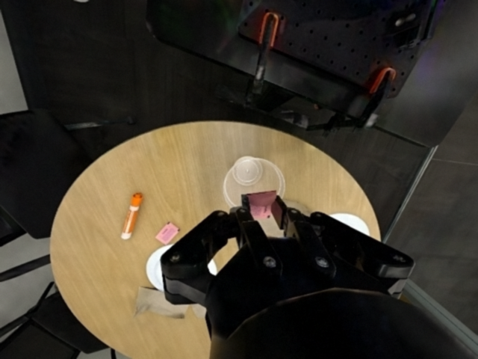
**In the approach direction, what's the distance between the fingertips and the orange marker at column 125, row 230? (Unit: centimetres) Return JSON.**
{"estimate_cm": 14.0}

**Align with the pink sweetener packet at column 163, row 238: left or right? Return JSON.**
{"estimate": "left"}

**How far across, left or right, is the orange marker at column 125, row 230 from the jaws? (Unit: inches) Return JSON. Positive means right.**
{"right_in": -11.1}

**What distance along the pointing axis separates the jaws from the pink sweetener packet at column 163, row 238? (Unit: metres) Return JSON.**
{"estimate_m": 0.156}

